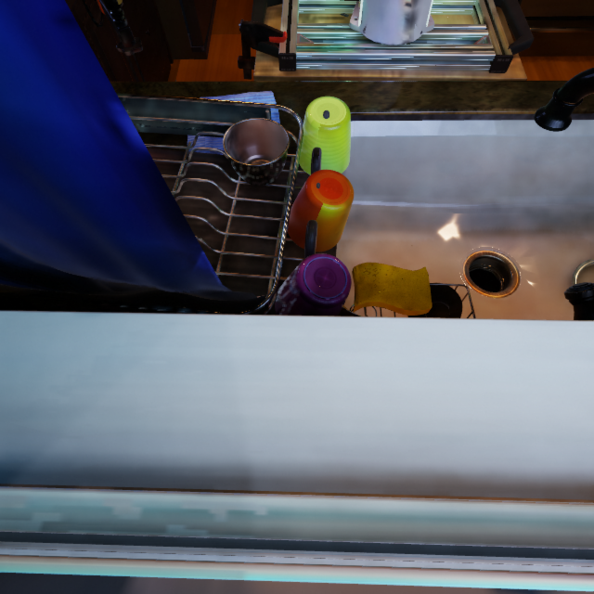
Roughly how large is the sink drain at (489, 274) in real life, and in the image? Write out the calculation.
True size ≈ 11.4 cm
Edges: (463, 274), (518, 274)
Size in pixels = 518 - 463 = 55 px
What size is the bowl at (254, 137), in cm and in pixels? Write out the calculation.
True size ≈ 9.1 cm
Edges: (247, 182), (261, 117)
Size in pixels = √((261 - 247)² + (182 - 117)²) = 66 px
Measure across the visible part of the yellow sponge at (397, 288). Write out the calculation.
True size ≈ 11.7 cm
Edges: (354, 286), (430, 291)
Size in pixels = √((430 - 354)² + (291 - 286)²) = 76 px
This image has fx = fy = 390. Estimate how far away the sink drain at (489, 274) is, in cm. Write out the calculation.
Depth = focal length × true size / size in pixels = 390 × 11.4 / 55 = 80.8 cm
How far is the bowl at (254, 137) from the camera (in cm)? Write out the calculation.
Depth = focal length × true size / size in pixels = 390 × 9.1 / 66 = 53.8 cm
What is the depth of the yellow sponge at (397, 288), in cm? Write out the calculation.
Depth = focal length × true size / size in pixels = 390 × 11.7 / 76 = 60.0 cm
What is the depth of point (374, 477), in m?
0.18
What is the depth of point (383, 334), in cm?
21.7
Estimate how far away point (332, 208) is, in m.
0.43
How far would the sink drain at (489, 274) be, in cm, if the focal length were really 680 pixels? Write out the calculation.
Depth = focal length × true size / size in pixels = 680 × 11.4 / 55 = 140.9 cm
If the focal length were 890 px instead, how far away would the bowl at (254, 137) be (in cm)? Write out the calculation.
Depth = focal length × true size / size in pixels = 890 × 9.1 / 66 = 122.7 cm
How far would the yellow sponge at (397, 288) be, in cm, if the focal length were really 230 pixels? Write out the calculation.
Depth = focal length × true size / size in pixels = 230 × 11.7 / 76 = 35.4 cm
